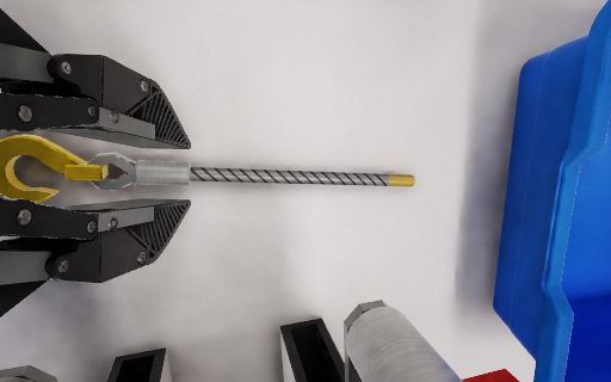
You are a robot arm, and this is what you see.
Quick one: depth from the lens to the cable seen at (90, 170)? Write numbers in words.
nineteen centimetres
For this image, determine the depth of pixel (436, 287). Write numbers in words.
twenty-seven centimetres
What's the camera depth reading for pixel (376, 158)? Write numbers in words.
twenty-four centimetres
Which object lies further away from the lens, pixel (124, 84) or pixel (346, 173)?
pixel (346, 173)
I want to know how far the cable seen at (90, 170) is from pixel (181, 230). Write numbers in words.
six centimetres
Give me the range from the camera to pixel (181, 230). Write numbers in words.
twenty-two centimetres
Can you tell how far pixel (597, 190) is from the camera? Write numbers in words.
twenty-eight centimetres
